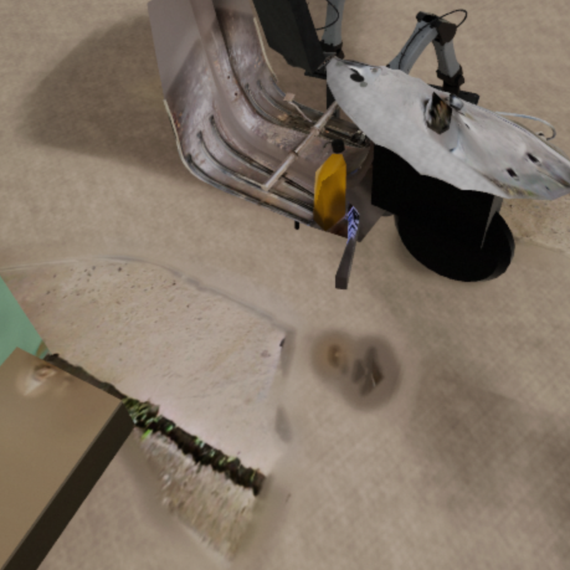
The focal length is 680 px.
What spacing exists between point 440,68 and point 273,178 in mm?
724

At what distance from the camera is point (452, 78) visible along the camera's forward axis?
2.309 metres

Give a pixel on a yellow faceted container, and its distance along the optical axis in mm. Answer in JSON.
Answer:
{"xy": [324, 185], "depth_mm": 1998}

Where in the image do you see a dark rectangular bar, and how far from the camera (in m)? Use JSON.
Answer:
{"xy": [347, 262], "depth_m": 1.967}

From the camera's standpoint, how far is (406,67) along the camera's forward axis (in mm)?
2059

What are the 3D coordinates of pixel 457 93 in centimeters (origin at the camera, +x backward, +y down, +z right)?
(-240.9, -69.7, 63.2)

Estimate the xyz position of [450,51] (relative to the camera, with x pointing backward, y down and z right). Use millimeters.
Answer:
(-2196, -781, 554)

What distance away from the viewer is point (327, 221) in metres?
2.096

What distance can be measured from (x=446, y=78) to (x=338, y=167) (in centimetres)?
65.2

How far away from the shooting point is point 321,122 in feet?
7.467

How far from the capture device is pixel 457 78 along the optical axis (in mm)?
2315

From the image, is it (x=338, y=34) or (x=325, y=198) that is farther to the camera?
(x=338, y=34)

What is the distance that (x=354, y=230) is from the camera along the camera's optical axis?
2.035 m

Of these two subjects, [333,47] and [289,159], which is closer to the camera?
[289,159]

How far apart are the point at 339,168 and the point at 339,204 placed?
137 mm

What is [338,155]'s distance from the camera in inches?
77.99

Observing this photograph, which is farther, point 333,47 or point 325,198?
point 333,47

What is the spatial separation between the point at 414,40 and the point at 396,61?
0.275ft

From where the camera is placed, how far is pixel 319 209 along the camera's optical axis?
2078mm
